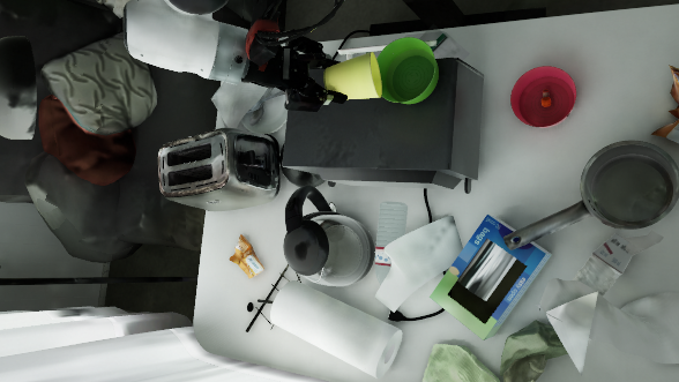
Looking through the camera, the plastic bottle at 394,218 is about 1.17 meters away.
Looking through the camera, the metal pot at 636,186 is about 1.01 meters away.
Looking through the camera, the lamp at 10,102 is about 0.97 meters away.
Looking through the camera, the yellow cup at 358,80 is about 0.90 meters away.
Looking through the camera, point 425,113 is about 1.01 meters away.
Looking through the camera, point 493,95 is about 1.16 meters away.
